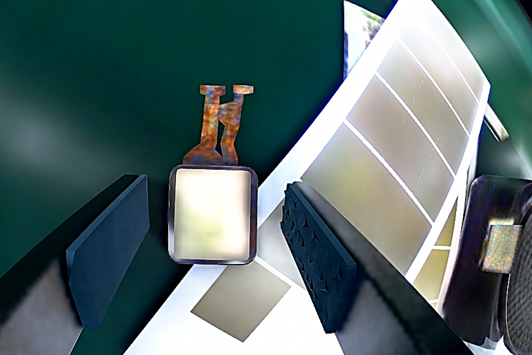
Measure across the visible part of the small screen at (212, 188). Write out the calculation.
True size ≈ 7.1 cm
Opposite edges: (211, 264), (215, 85)
Size in the image = sqrt((215 - 211)^2 + (264 - 85)^2) = 179 px
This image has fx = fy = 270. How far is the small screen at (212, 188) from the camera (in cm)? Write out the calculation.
Depth = focal length * true size / size in the image = 270 * 7.1 / 179 = 10.7 cm
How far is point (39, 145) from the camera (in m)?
0.093
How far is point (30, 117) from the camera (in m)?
0.092
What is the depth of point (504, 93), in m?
0.162
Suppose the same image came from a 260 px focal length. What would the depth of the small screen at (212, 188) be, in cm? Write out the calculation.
Depth = focal length * true size / size in the image = 260 * 7.1 / 179 = 10.3 cm
